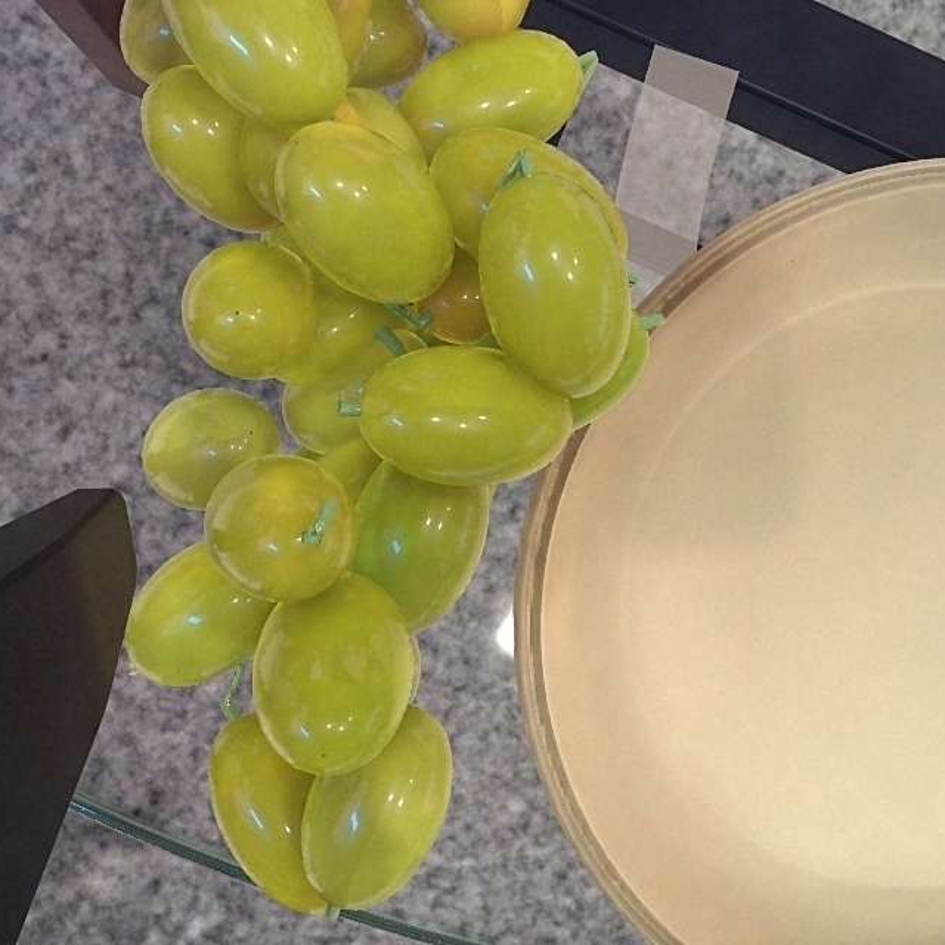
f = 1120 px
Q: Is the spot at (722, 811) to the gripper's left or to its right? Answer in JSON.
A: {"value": "right"}
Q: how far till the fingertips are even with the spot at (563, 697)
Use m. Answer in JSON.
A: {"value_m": 0.10}
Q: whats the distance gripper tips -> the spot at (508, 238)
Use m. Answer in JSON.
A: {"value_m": 0.05}
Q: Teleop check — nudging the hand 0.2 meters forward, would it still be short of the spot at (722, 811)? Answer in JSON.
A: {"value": false}
